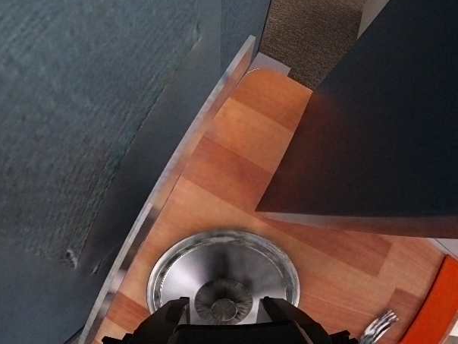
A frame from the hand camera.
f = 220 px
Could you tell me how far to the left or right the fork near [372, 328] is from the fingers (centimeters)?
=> 12.2 centimeters to the right to line up with the fork near [372, 328].
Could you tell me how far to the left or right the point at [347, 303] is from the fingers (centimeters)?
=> 9.0 centimeters to the right to line up with the point at [347, 303].
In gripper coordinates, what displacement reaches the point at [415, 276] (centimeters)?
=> The TCP reaches the point at [415, 276] after a tool-frame translation of 16.9 centimeters to the right, 1.6 centimeters down and 2.1 centimeters forward.
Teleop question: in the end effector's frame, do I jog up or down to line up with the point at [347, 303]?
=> For pointing at the point at [347, 303], the required vertical shift in the gripper frame is down.
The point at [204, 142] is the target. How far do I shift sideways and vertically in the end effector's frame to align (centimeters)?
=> To center the point at [204, 142] on the tool axis, the gripper moves 1.1 centimeters to the left and 9.6 centimeters up.
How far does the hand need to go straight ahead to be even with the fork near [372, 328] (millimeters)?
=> The fork near [372, 328]: 19 millimeters.
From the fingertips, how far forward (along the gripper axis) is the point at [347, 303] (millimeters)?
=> 22 millimeters forward.
